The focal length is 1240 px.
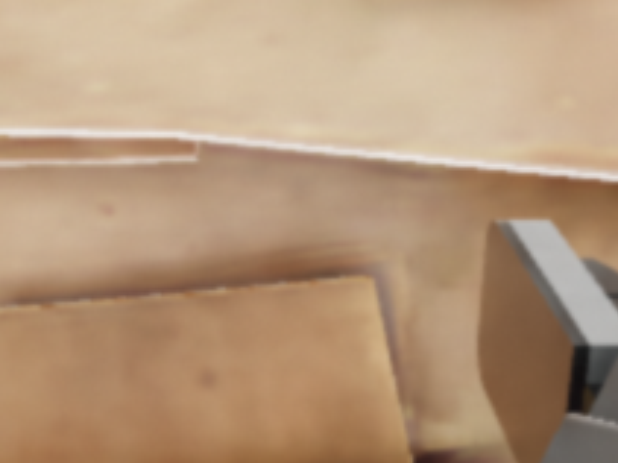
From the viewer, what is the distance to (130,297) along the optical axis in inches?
9.81

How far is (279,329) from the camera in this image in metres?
0.245

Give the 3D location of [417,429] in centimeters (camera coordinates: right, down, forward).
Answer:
(2.2, 4.1, 25.8)

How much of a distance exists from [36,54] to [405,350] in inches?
3.80

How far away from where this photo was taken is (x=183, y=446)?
243mm

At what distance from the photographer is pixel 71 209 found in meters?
0.253

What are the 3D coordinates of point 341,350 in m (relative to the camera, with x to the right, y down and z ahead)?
(0.006, 0.023, 0.246)

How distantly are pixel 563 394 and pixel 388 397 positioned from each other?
12.5cm

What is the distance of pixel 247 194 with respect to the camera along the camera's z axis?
10.11 inches

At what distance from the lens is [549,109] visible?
9.27 inches

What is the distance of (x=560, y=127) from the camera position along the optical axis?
235 millimetres

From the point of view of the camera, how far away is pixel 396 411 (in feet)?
0.808

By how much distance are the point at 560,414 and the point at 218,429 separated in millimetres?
129

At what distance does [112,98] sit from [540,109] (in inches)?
3.15

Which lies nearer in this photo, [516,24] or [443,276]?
[516,24]
